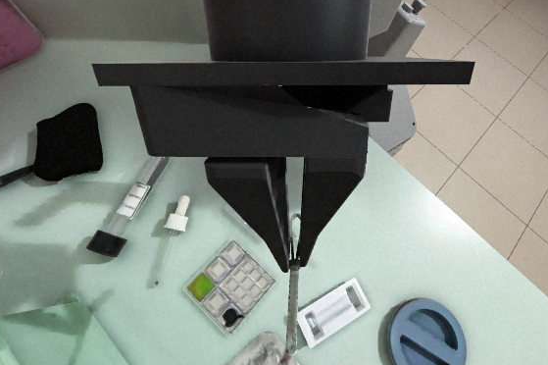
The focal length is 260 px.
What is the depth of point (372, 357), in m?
0.291
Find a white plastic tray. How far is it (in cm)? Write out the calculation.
Position in the image: (316, 328)
Edge pixels: (302, 331), (363, 293)
Size in pixels = sqrt((363 - 302)^2 + (331 - 293)^2) = 72 px
True size ≈ 8.1 cm
Distance = focal length * true size / size in pixels = 260 * 8.1 / 72 = 29.2 cm
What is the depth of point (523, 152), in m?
1.345
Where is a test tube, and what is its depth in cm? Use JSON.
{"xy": [121, 219], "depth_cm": 28.6}
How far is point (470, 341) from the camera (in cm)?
30.9
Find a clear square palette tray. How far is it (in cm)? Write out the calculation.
Position in the image: (246, 285)
Edge pixels: (207, 263), (254, 309)
Size in pixels = sqrt((254 - 207)^2 + (309 - 263)^2) = 66 px
True size ≈ 7.6 cm
Distance = focal length * true size / size in pixels = 260 * 7.6 / 66 = 29.9 cm
